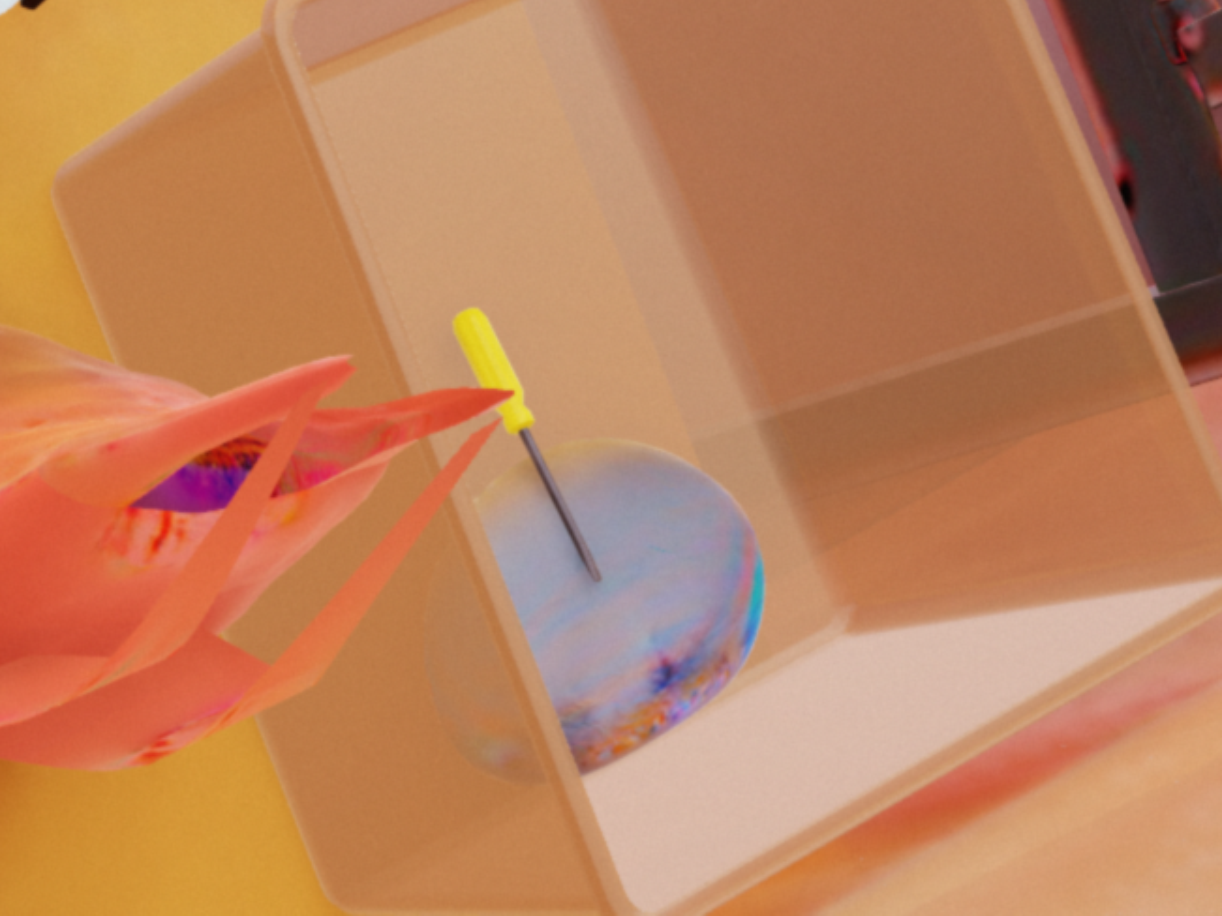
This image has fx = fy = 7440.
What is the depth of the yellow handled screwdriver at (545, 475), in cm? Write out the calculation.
Physical size ≈ 9.5 cm
Opposite edges: (463, 311), (598, 581)
Apparent size = √((598 - 463)² + (581 - 311)²) = 302 px
Depth = focal length · physical size / apparent size = 7440 · 9.5 / 302 = 234.0 cm
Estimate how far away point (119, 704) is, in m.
2.015
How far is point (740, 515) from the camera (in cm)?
237.9
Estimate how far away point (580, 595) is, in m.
2.314
